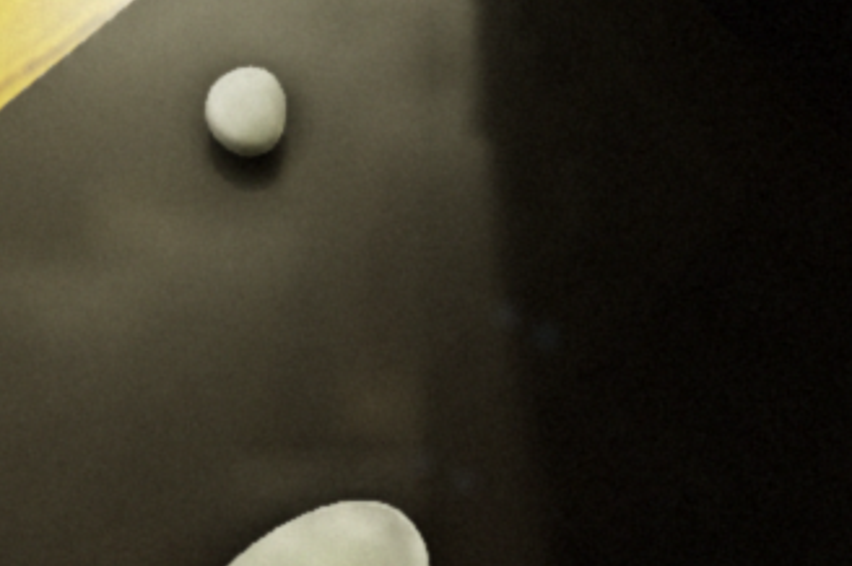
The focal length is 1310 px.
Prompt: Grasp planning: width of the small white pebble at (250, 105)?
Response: 0.02 m.

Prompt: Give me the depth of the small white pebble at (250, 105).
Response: 0.32 m.

